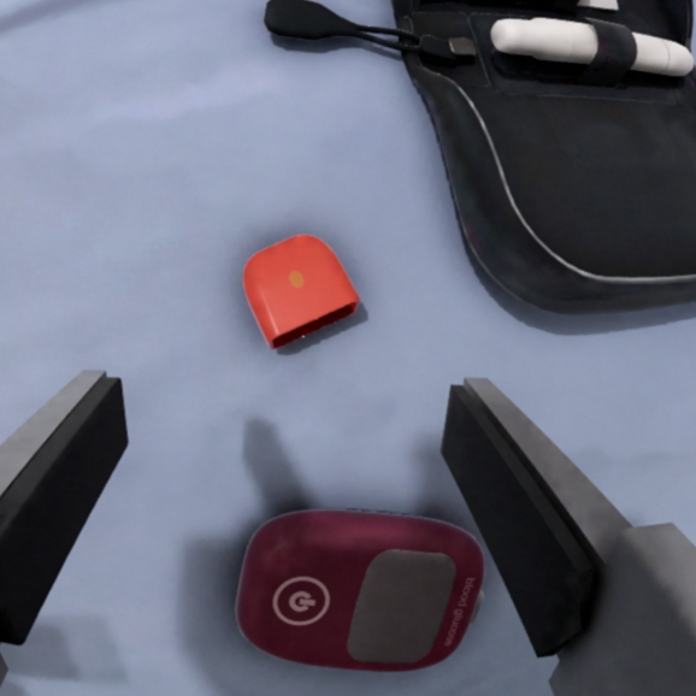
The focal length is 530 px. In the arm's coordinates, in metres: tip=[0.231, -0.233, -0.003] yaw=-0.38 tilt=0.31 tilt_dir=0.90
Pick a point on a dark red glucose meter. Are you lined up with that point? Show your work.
Dark red glucose meter: pixel (410, 590)
Where the gripper would land: (262, 377)
Offset right in the image ≈ 0.045 m
Offset up in the image ≈ -0.063 m
Image right, in the arm's axes = (cos(yaw), sin(yaw)) = (cos(-0.38), sin(-0.38)) = (0.929, -0.371)
Image up, in the arm's axes = (-sin(yaw), cos(yaw)) = (0.371, 0.929)
Move = offset right · image right + offset up · image up = 0.045 · (0.929, -0.371) + (-0.063) · (0.371, 0.929) = (0.018, -0.075) m
New position = tip + move = (0.231, -0.233) + (0.018, -0.075) = (0.249, -0.308) m
Length of the move = √(0.018² + (-0.075)²) = 0.077 m
Lined up (within 0.02 m)? 0.077 ≥ 0.02, so no
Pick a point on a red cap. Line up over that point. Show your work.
Red cap: pixel (313, 290)
Where the gripper would land: (262, 377)
Offset right in the image ≈ 0.012 m
Offset up in the image ≈ 0.024 m
Image right, in the arm's axes = (cos(yaw), sin(yaw)) = (cos(-0.38), sin(-0.38)) = (0.929, -0.371)
Image up, in the arm's axes = (-sin(yaw), cos(yaw)) = (0.371, 0.929)
Move = offset right · image right + offset up · image up = 0.012 · (0.929, -0.371) + 0.024 · (0.371, 0.929) = (0.020, 0.018) m
New position = tip + move = (0.231, -0.233) + (0.020, 0.018) = (0.251, -0.215) m
Length of the move = √(0.020² + 0.018²) = 0.027 m
Already lined up (within 0.02 m)? 0.027 ≥ 0.02, so no
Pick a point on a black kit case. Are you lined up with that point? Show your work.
Black kit case: pixel (541, 145)
Where the gripper would land: (262, 377)
Offset right in the image ≈ 0.092 m
Offset up in the image ≈ 0.080 m
Image right, in the arm's axes = (cos(yaw), sin(yaw)) = (cos(-0.38), sin(-0.38)) = (0.929, -0.371)
Image up, in the arm's axes = (-sin(yaw), cos(yaw)) = (0.371, 0.929)
Move = offset right · image right + offset up · image up = 0.092 · (0.929, -0.371) + 0.080 · (0.371, 0.929) = (0.115, 0.040) m
New position = tip + move = (0.231, -0.233) + (0.115, 0.040) = (0.346, -0.193) m
Length of the move = √(0.115² + 0.040²) = 0.122 m
Lined up (within 0.02 m)? 0.122 ≥ 0.02, so no
